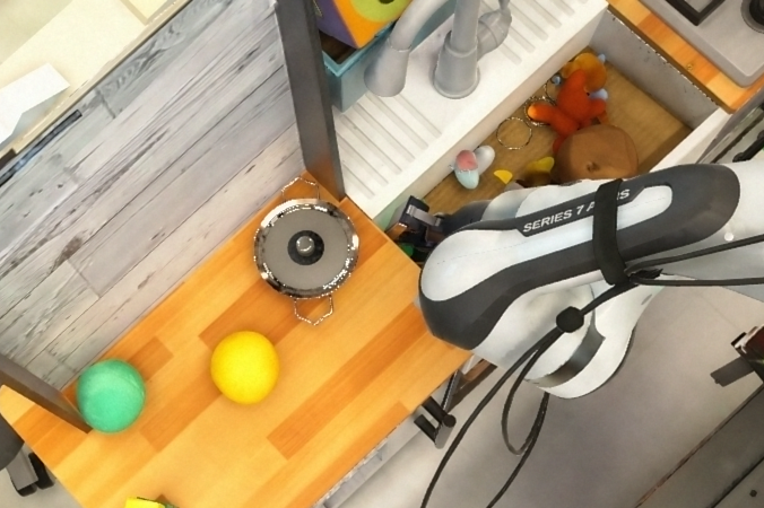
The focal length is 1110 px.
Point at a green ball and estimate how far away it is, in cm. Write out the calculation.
Location: (110, 404)
Opposite edges: (96, 364), (127, 427)
Size in the image = sqrt((127 - 96)^2 + (427 - 364)^2) = 70 px
Real size ≈ 6.7 cm
Distance = focal length * real size / size in the image = 1110 * 6.7 / 70 = 106.2 cm
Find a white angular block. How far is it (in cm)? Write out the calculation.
Location: (18, 106)
Opposite edges: (2, 88), (34, 121)
Size in the image = sqrt((34 - 2)^2 + (121 - 88)^2) = 46 px
Real size ≈ 2.5 cm
Distance = focal length * real size / size in the image = 1110 * 2.5 / 46 = 60.3 cm
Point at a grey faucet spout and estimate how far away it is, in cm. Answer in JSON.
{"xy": [388, 70], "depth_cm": 95.1}
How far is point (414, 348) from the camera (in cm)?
106.3
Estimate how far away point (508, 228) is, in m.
0.820
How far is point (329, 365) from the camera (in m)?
1.069
